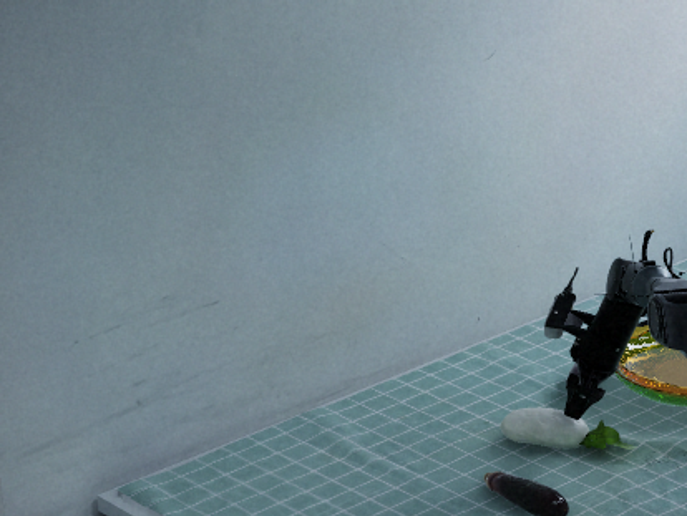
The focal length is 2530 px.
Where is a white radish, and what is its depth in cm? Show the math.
Pixel: (541, 423)
Edges: (503, 420), (620, 437)
Span in pixels = √((620 - 503)² + (437 - 420)²) = 118 px
True span ≈ 17.2 cm
Distance from the camera = focal length · true span / span in pixels = 2530 · 17.2 / 118 = 368.8 cm
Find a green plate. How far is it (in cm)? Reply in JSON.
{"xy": [677, 397], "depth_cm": 366.4}
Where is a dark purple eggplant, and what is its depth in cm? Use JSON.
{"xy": [516, 488], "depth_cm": 342.2}
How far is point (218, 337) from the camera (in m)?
3.576
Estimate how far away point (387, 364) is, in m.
3.827
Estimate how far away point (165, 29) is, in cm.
333.9
